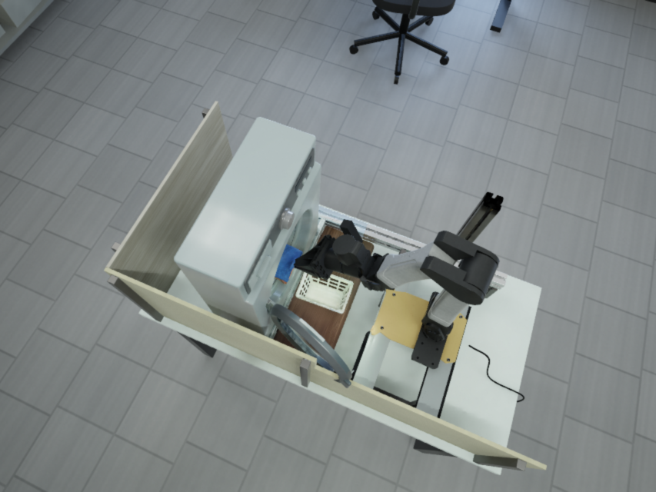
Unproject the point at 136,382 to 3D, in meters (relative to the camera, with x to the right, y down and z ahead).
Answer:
(-0.891, 0.633, 1.992)

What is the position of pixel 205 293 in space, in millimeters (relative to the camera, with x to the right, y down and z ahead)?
(-275, 106, 968)

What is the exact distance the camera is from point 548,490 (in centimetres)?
190.1

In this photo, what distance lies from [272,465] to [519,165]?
2076mm

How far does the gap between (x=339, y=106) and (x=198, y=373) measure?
1748 mm

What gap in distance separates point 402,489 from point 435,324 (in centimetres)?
118.9

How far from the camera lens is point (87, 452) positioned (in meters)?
1.86

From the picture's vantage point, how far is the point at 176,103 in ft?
8.73

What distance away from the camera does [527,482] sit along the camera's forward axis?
1.91 m

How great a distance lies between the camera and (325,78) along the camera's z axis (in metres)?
2.79

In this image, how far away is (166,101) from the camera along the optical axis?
266.5 centimetres

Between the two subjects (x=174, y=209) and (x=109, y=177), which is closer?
(x=174, y=209)

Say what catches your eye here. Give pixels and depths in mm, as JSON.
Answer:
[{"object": "washing machine soap drawer", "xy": [264, 263], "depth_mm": 876}, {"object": "white plastic basket", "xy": [333, 296], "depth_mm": 1300}, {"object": "washing machine door", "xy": [297, 334], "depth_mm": 1090}]

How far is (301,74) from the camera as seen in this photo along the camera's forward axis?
279.4 centimetres

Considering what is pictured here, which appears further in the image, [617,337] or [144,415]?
[617,337]

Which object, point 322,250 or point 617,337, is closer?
point 322,250

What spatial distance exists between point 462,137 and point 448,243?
2.01 meters

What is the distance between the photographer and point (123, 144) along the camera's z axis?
252.3 centimetres
